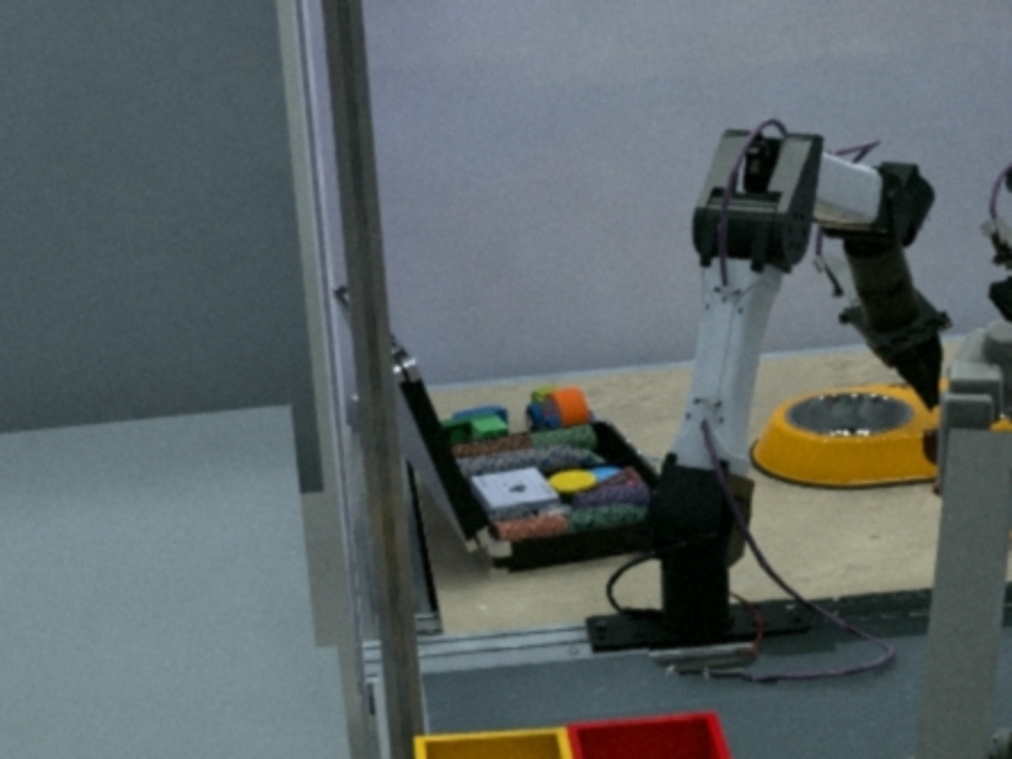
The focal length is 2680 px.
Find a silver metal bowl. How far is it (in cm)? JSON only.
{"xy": [821, 420], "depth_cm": 290.6}
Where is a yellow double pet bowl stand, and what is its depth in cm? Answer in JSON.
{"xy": [826, 470], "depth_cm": 278.3}
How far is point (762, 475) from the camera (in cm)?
283.4
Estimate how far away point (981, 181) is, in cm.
314.8
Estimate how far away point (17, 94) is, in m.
3.093
